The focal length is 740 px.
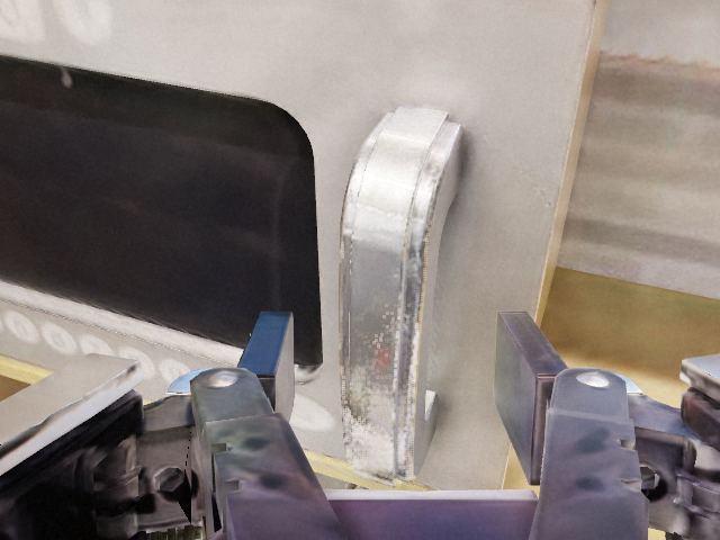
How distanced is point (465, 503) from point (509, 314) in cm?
7.5

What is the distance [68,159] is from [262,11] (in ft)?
0.309

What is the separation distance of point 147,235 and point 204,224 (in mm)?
23

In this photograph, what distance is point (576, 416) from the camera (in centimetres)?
9.5

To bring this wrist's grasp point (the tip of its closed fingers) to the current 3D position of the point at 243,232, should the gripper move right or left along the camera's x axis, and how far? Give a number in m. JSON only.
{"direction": "left", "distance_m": 0.041}

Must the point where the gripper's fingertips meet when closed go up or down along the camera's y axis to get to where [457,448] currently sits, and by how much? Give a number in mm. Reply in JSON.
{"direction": "down", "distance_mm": 38}

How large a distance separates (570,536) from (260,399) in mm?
53

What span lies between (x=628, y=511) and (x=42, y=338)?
0.794ft

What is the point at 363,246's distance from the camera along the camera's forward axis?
0.149 m

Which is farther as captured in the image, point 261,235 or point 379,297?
point 261,235

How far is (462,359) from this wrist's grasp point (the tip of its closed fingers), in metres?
0.042

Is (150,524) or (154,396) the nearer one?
(150,524)

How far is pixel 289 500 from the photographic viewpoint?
77 mm

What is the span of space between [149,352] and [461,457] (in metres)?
0.110

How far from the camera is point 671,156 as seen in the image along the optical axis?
286 millimetres

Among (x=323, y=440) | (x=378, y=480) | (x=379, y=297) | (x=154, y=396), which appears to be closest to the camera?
(x=379, y=297)

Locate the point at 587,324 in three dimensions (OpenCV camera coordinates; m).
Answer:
(0.093, 0.022, 0.302)

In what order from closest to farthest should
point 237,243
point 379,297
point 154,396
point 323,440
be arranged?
point 379,297 < point 237,243 < point 323,440 < point 154,396

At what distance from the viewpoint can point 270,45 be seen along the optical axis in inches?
6.51

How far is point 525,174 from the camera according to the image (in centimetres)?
16.2

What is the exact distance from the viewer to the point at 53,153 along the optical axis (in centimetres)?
22.4

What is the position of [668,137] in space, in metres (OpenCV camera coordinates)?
(0.118, -0.051, 0.282)

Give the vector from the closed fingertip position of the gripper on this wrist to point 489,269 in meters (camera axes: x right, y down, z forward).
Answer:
(0.024, -0.017, 0.014)

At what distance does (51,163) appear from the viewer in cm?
22.7

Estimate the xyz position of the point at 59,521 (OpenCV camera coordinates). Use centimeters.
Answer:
(-4.0, 3.3, 9.7)

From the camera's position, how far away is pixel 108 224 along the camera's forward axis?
0.234 metres

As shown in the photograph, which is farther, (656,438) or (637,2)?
(637,2)
